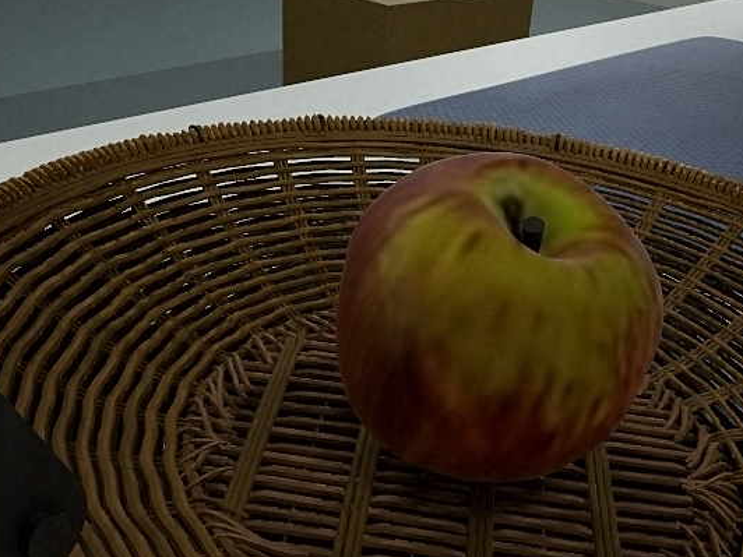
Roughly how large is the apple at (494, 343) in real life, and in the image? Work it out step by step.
Real size ~ 7.5 cm
Edges: (472, 481), (526, 155)
Size in pixels = sqrt((526 - 472)**2 + (481 - 155)**2) = 330 px
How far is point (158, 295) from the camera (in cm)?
26.1
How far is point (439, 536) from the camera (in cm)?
20.5
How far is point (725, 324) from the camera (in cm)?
28.4
